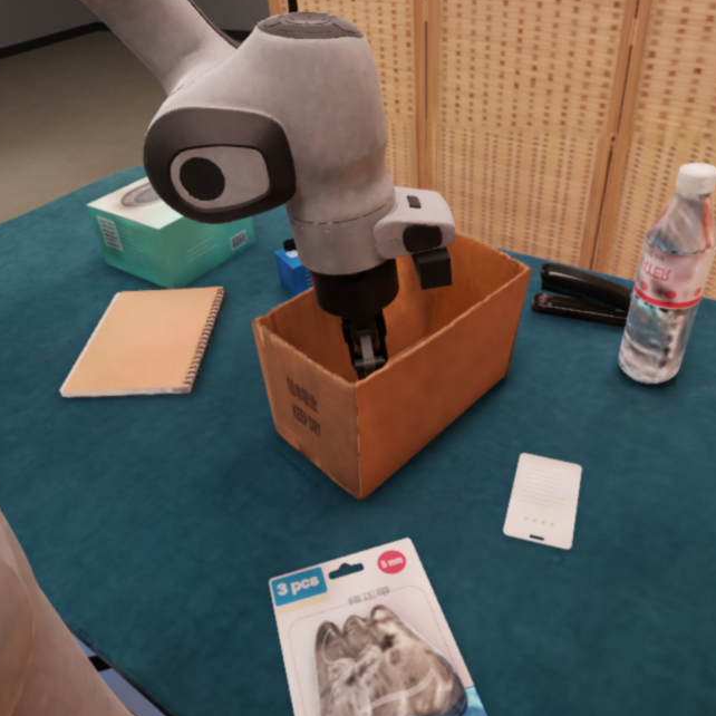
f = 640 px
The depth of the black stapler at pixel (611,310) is 30 inches.
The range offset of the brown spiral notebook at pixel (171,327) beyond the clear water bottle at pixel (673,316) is 8 inches.
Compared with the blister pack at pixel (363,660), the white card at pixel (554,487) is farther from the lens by 5 inches.
